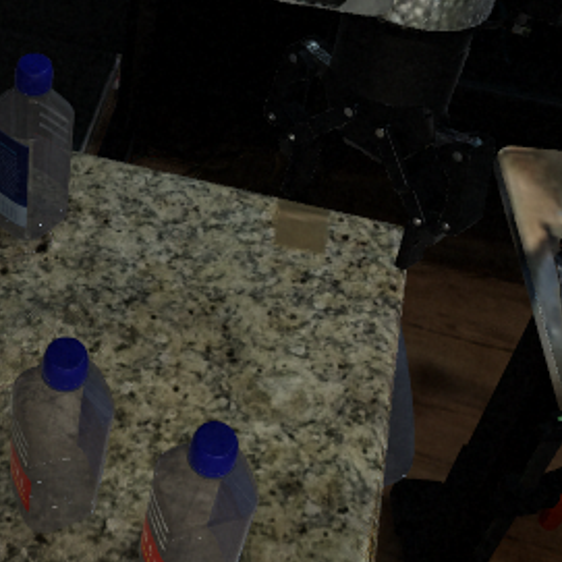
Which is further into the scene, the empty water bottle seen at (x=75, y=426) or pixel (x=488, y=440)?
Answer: Pixel (x=488, y=440).
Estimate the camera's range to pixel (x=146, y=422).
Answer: 39.7 inches.
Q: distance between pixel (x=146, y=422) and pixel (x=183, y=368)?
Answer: 2.5 inches.
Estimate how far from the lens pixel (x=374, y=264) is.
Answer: 45.7 inches.
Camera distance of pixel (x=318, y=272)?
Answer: 45.0 inches.
